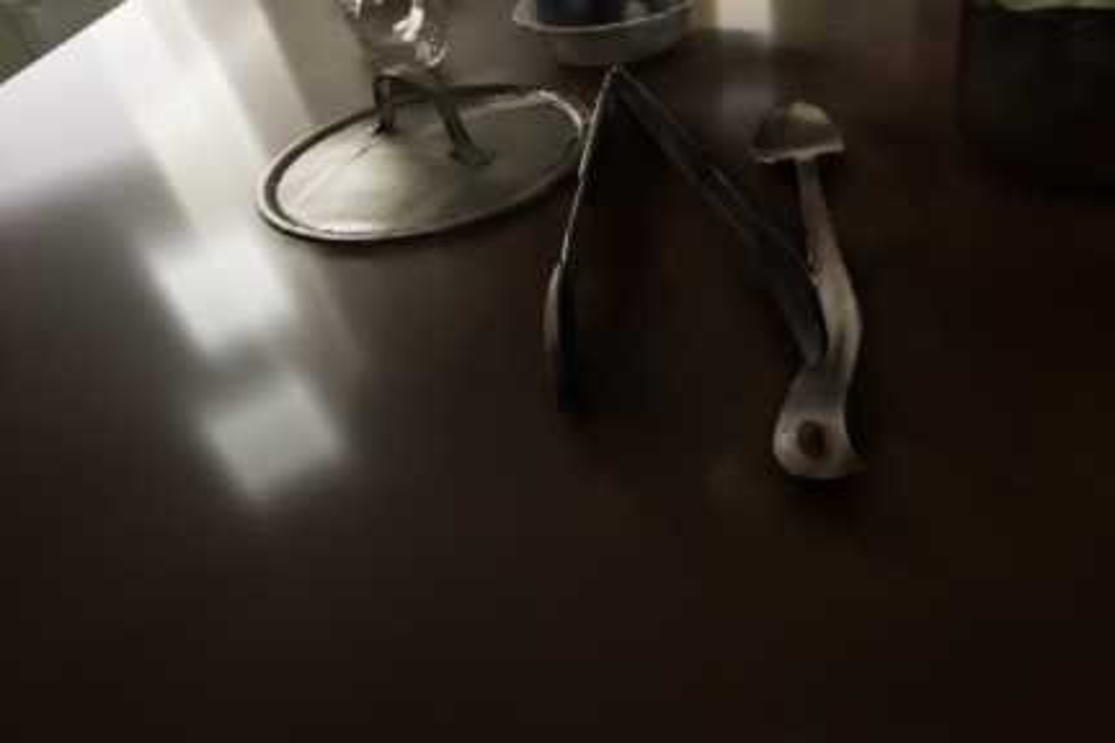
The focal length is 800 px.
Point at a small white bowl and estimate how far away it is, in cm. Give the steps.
Location: (584, 39)
Opposite edges: (534, 33), (683, 33)
Apparent size = 683 - 534 = 149 px
Actual size ≈ 10.0 cm
Distance from the camera = focal length · actual size / apparent size = 800 · 10.0 / 149 = 53.7 cm
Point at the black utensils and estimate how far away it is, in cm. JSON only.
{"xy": [814, 341], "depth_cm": 27.3}
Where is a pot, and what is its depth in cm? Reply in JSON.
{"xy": [1023, 94], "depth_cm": 33.7}
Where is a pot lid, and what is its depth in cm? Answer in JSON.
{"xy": [414, 171], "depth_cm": 42.7}
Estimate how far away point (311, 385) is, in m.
0.308
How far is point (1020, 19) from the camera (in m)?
0.323
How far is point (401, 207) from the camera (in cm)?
40.6
